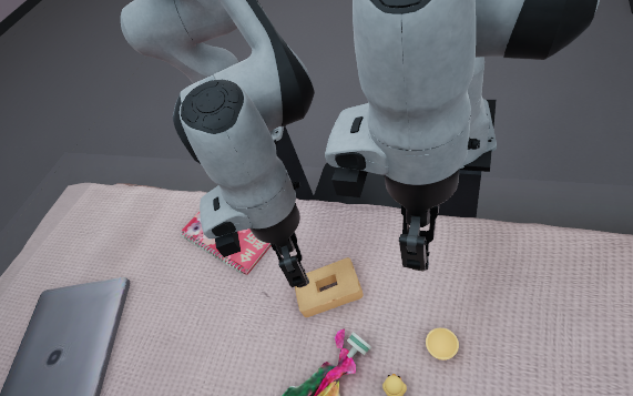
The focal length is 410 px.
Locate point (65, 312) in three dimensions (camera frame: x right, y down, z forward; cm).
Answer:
(-52.4, 23.9, 84.5)

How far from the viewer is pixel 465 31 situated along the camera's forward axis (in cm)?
26.5

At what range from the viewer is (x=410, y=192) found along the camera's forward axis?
38.9 centimetres

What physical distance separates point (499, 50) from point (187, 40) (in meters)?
0.634

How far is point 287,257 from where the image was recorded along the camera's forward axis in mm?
564

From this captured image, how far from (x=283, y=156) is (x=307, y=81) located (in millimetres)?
587

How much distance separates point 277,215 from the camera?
1.703ft

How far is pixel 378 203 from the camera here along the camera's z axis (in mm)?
1531

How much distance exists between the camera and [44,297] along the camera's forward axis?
883 mm

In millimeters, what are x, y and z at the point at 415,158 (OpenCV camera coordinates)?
(82, -33, 339)

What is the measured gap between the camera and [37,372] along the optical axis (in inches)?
30.50

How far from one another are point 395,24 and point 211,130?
225mm

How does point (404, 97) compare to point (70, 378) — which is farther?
point (70, 378)

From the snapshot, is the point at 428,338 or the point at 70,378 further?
the point at 70,378

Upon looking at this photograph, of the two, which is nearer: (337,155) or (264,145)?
(337,155)

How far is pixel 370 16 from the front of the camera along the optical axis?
262 mm

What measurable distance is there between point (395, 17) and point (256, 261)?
25.14 inches
